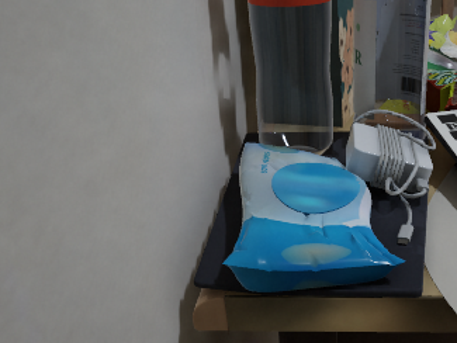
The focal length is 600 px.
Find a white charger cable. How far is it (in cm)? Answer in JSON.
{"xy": [378, 152], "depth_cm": 56.4}
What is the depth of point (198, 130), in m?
0.540
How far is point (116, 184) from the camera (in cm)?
34.5
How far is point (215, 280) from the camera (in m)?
0.460
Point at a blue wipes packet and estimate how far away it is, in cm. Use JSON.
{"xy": [298, 203], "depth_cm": 49.8}
